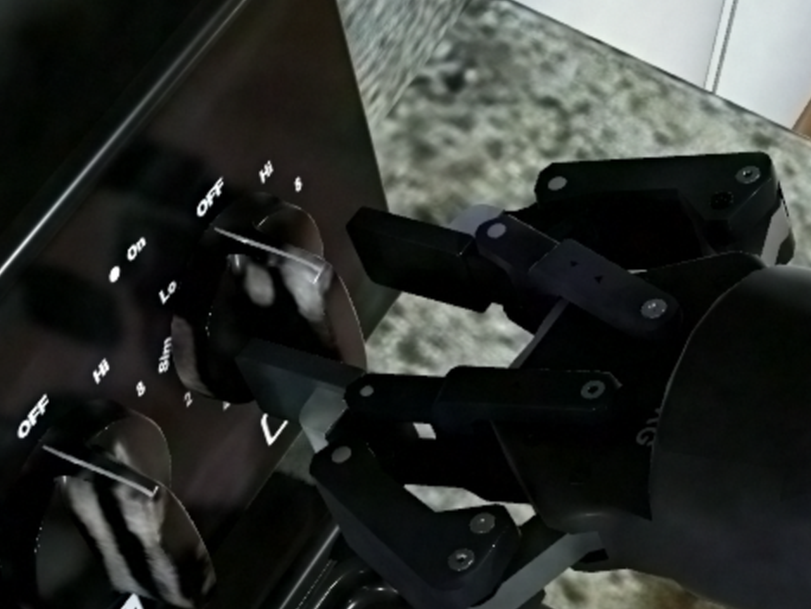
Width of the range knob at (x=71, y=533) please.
Something like 1.6 inches.

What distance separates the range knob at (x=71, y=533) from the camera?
That's 21.6 inches.

